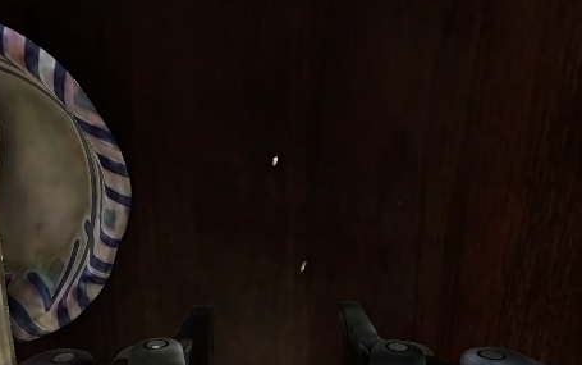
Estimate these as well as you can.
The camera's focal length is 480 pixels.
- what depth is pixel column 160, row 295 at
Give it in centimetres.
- About 24.7 centimetres from the camera.
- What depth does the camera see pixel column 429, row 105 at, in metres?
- Its depth is about 0.228 metres.
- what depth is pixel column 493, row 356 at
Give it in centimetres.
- 10.3 centimetres or so.
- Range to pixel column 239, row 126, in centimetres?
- About 22.7 centimetres from the camera.
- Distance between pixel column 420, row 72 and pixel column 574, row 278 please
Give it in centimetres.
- Looks like 13.7 centimetres.
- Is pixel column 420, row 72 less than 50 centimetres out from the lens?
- yes
